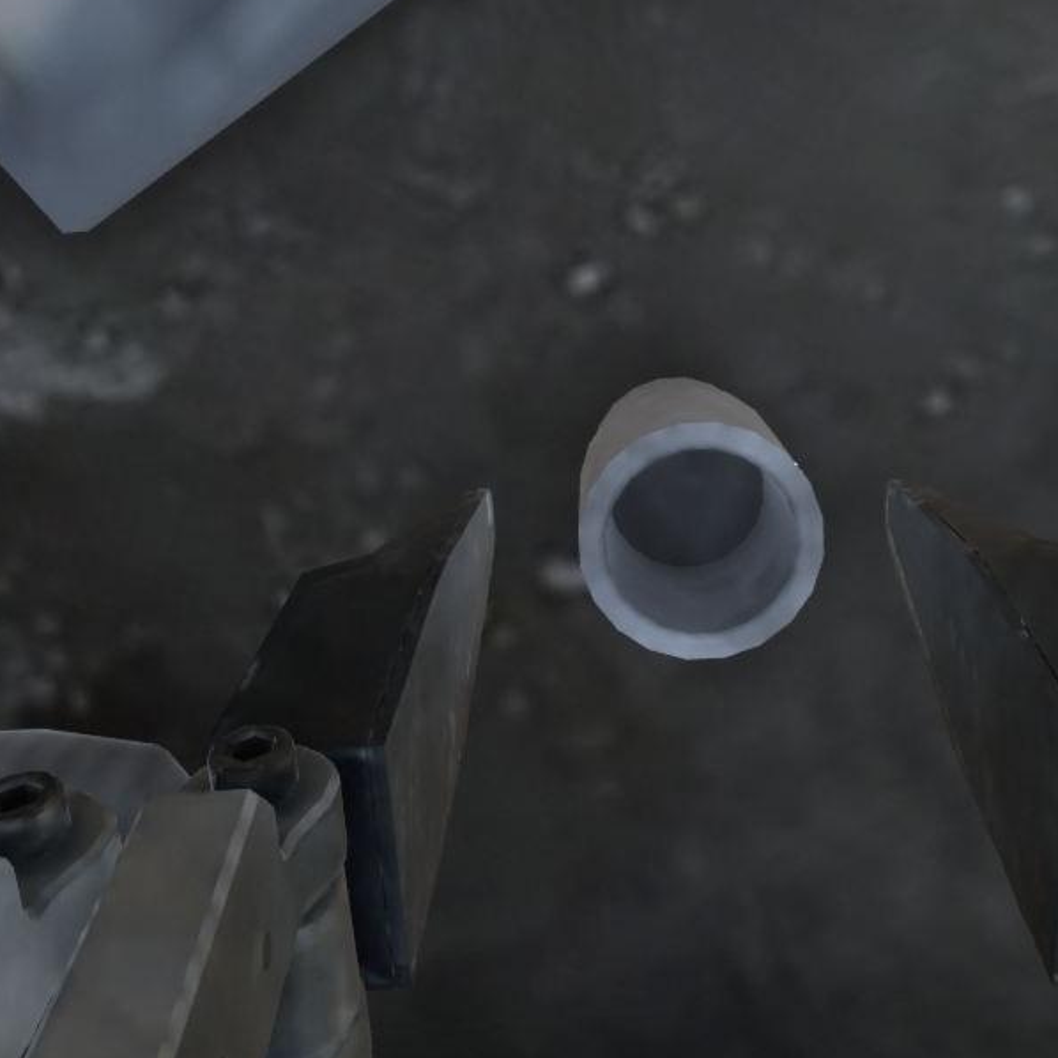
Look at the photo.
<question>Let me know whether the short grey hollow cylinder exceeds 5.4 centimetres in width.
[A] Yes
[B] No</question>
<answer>B</answer>
